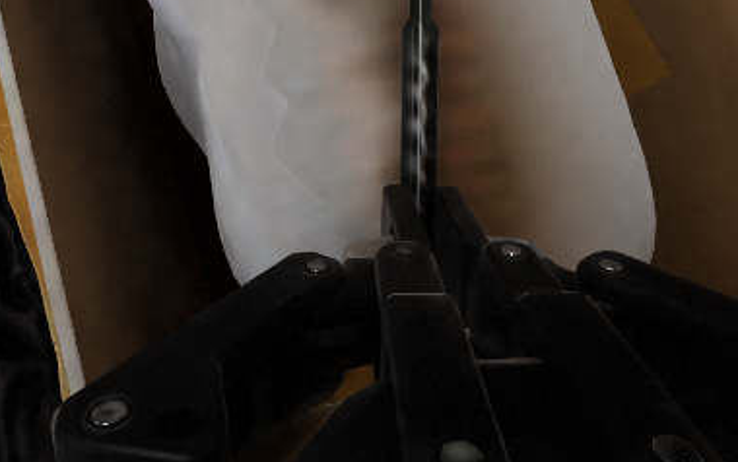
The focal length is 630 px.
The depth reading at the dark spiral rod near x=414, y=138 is 16.4 centimetres.
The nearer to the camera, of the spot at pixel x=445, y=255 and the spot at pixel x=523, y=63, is the spot at pixel x=445, y=255.
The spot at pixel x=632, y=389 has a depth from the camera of 8.7 centimetres.
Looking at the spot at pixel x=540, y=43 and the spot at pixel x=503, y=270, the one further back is the spot at pixel x=540, y=43.
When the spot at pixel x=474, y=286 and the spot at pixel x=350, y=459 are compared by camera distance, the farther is the spot at pixel x=474, y=286.
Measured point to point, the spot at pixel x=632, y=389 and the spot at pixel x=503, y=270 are 3.9 centimetres apart.
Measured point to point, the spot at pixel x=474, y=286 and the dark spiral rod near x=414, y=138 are 4.7 centimetres apart.
